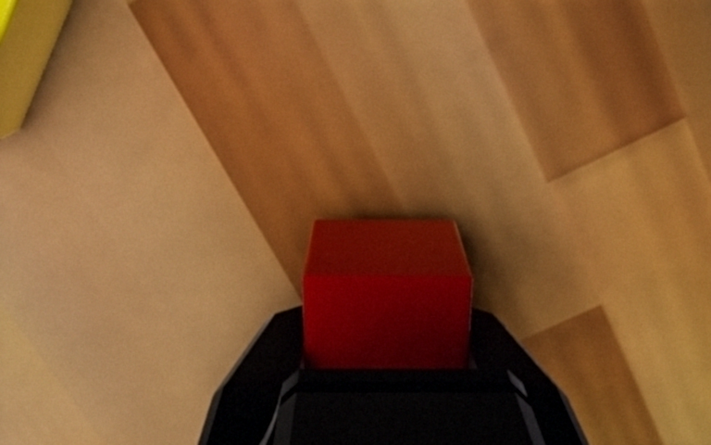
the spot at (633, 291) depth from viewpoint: 7 inches
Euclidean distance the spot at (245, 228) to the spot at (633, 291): 4 inches
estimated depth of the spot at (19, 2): 5 inches
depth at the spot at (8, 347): 7 inches
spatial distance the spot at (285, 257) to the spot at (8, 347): 3 inches
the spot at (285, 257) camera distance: 7 inches
